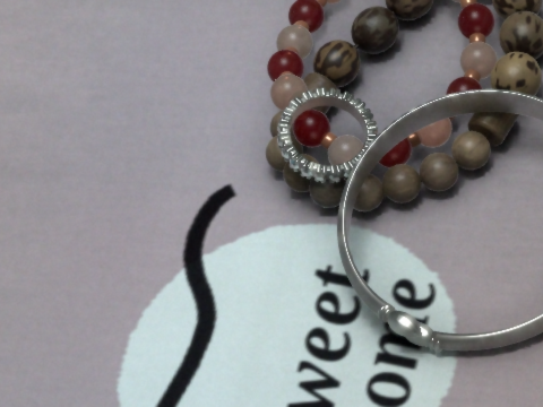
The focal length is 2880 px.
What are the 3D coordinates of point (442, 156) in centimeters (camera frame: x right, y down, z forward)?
(3.6, -1.0, 60.4)

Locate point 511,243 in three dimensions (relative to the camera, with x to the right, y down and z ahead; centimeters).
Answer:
(5.0, 0.8, 59.6)

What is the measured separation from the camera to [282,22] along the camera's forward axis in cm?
65.2

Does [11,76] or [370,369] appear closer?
[370,369]

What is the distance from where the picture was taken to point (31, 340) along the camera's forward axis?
61.0 cm

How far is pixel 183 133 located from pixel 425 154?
57mm

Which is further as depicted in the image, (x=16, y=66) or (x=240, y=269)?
(x=16, y=66)

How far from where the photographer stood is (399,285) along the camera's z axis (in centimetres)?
59.6

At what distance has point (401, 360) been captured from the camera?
584 millimetres

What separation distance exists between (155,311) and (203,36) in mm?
78

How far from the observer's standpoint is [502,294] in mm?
588

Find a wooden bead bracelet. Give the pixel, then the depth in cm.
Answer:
[442, 172], 60.3 cm

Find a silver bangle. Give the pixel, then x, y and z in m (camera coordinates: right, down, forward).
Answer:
[542, 111], at (0.056, -0.019, 0.600)

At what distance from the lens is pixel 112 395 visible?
0.596 m

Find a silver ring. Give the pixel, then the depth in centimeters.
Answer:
[336, 101], 61.3 centimeters

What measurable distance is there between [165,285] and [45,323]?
0.027m

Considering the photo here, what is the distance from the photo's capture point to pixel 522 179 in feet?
1.989

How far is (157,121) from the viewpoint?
2.107 ft

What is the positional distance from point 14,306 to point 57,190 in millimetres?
32
